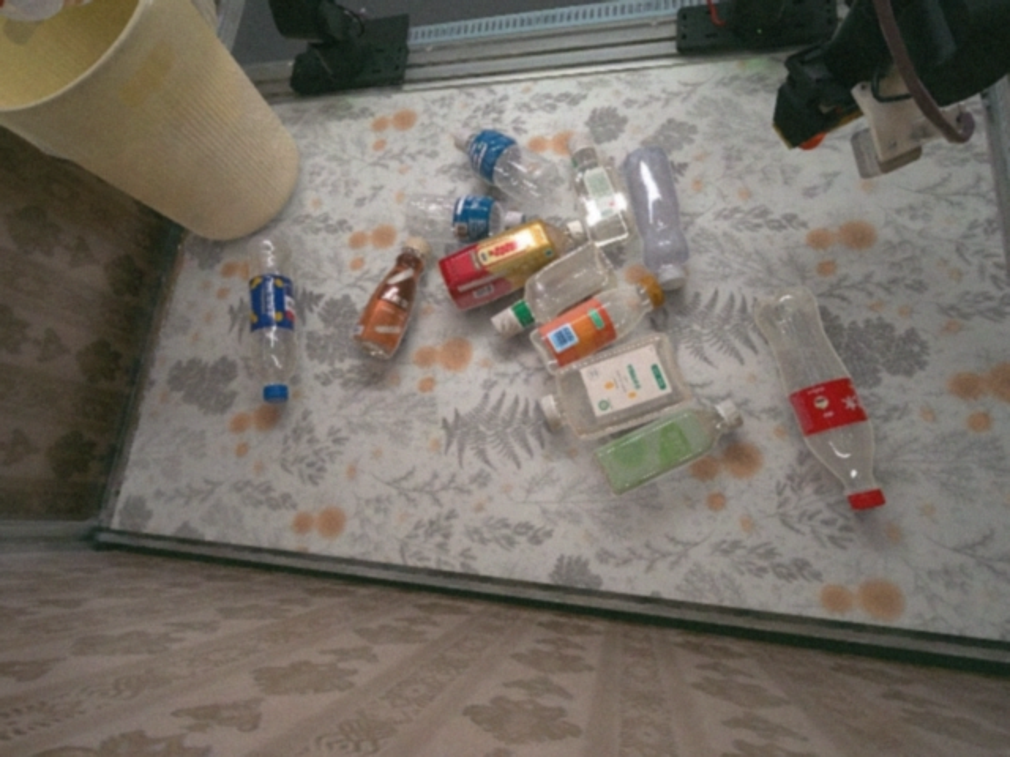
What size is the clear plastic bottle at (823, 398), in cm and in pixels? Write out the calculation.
Physical size ≈ 22.1 cm
Edge pixels: (775, 291), (866, 494)
Apparent size = sqrt((866 - 775)^2 + (494 - 291)^2) = 222 px
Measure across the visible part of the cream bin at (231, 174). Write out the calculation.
Physical size ≈ 21.7 cm
Edge pixels: (151, 206), (269, 106)
Apparent size = sqrt((269 - 151)^2 + (206 - 106)^2) = 155 px
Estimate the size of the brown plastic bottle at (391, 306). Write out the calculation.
Physical size ≈ 15.6 cm
Edge pixels: (368, 353), (420, 249)
Apparent size = sqrt((420 - 368)^2 + (353 - 249)^2) = 116 px
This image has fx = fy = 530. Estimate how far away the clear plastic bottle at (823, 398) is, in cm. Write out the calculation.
Depth = focal length * physical size / apparent size = 530 * 22.1 / 222 = 52.8 cm
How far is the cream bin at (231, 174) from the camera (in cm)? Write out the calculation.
Depth = focal length * physical size / apparent size = 530 * 21.7 / 155 = 74.2 cm
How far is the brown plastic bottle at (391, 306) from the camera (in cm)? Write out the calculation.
Depth = focal length * physical size / apparent size = 530 * 15.6 / 116 = 71.3 cm
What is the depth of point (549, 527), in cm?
60.8
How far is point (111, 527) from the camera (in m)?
0.735
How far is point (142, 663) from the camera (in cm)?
33.2
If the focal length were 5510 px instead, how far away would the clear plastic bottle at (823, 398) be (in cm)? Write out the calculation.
Depth = focal length * physical size / apparent size = 5510 * 22.1 / 222 = 548.5 cm
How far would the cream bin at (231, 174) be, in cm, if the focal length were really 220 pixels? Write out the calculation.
Depth = focal length * physical size / apparent size = 220 * 21.7 / 155 = 30.8 cm
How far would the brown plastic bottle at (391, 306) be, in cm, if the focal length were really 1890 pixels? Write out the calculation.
Depth = focal length * physical size / apparent size = 1890 * 15.6 / 116 = 254.2 cm
